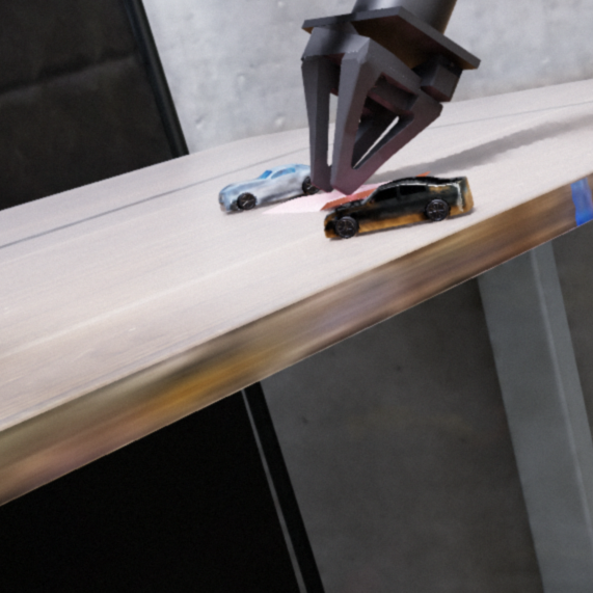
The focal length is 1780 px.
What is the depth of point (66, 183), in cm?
168.2
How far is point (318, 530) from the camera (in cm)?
191.2
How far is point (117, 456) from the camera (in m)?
1.698
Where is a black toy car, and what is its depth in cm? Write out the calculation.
Pixel: (421, 204)
Edge pixels: (325, 217), (470, 190)
Span in the image = sqrt((470 - 325)^2 + (217 - 190)^2) = 147 px
True span: about 7.3 cm
Depth = focal length * true span / span in the image = 1780 * 7.3 / 147 = 88.4 cm
